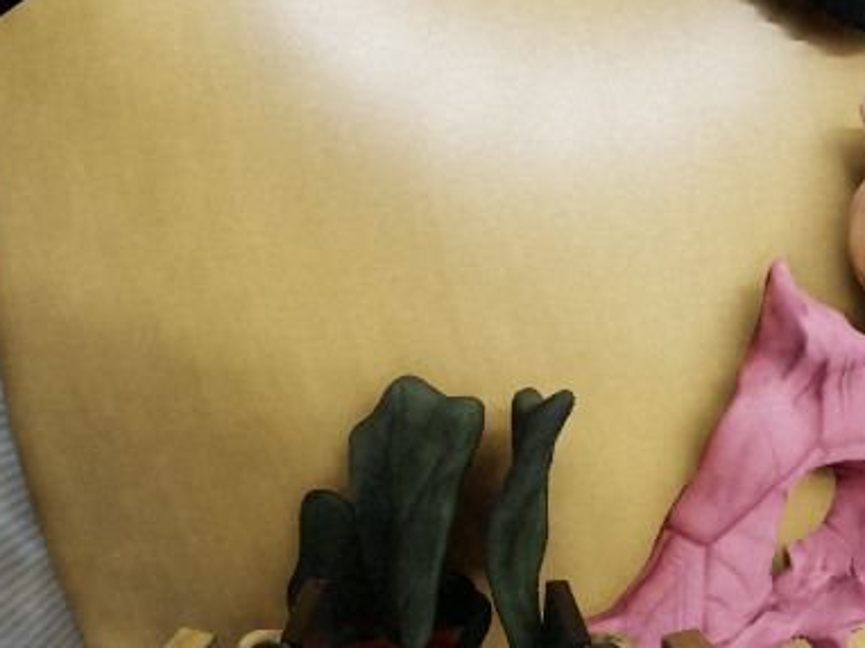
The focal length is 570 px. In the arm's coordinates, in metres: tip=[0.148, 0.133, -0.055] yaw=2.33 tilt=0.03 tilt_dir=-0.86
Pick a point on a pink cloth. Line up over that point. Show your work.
Pink cloth: at (827, 418)
Where the gripper would land: (439, 581)
Offset right in the picture ≈ 0.141 m
Offset up in the picture ≈ 0.053 m
Picture right, in the arm's axes = (cos(yaw), sin(yaw)) = (cos(2.33), sin(2.33)) = (-0.688, 0.725)
Picture up, in the arm's axes = (-sin(yaw), cos(yaw)) = (-0.725, -0.688)
Move = offset right × picture right + offset up × picture up = 0.141 × (-0.688, 0.725) + 0.053 × (-0.725, -0.688) = (-0.135, 0.066) m
Target = tip + move = (0.148, 0.133) + (-0.135, 0.066) = (0.013, 0.199) m
Distance to move = √((-0.135)² + 0.066²) = 0.150 m
Already lined up (within 0.02 m)? 0.150 ≥ 0.02, so no
